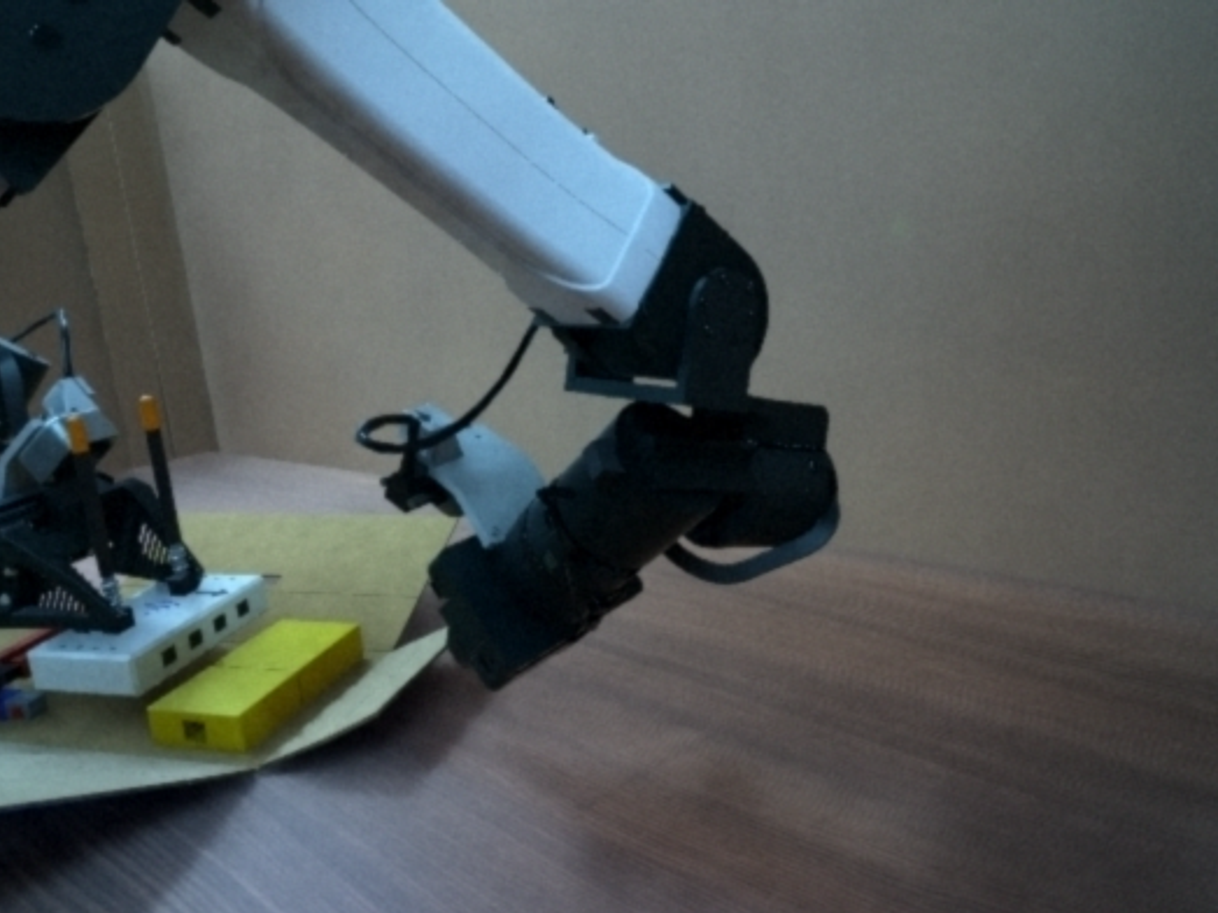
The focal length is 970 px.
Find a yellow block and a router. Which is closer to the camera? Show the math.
Yellow block: at (236, 702), depth ≈ 53.8 cm
Router: at (213, 611), depth ≈ 61.3 cm
Comparison: 53.8 < 61.3
Closer to the camera: yellow block
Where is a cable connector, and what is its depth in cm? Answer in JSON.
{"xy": [31, 709], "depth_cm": 58.8}
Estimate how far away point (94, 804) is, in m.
0.497
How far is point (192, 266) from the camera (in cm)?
134.7
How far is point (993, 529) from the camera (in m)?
0.707
